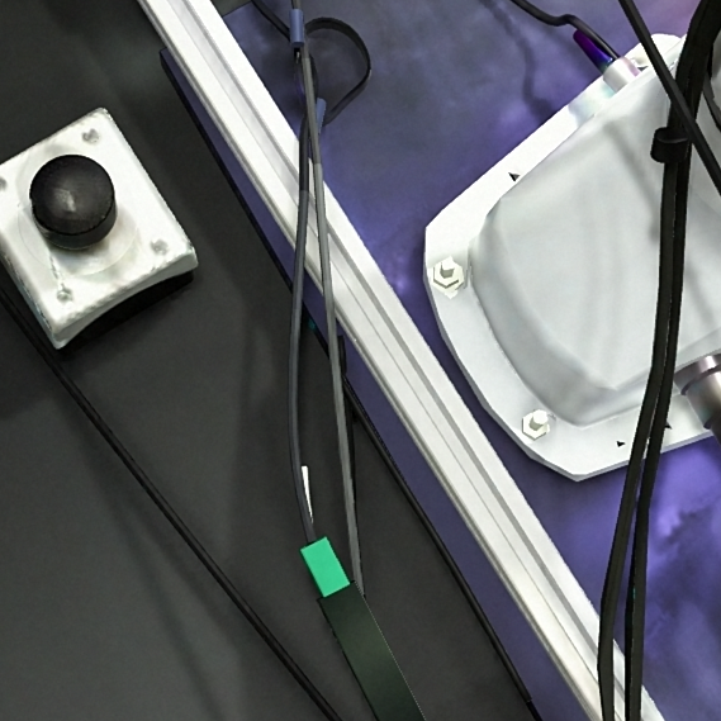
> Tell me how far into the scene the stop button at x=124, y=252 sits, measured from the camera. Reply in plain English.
Approximately 4.3 ft.
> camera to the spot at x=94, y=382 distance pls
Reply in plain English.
It's roughly 4.4 ft from the lens.
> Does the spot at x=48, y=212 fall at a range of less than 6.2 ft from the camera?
yes
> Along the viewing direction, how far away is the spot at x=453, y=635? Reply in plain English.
4.4 ft, roughly.
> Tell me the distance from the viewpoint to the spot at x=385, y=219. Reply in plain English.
The depth is 4.4 ft.
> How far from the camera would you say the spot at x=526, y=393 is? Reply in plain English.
Maybe 4.3 ft.
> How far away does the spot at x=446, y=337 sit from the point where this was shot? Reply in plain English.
The spot at x=446, y=337 sits about 4.3 ft away.
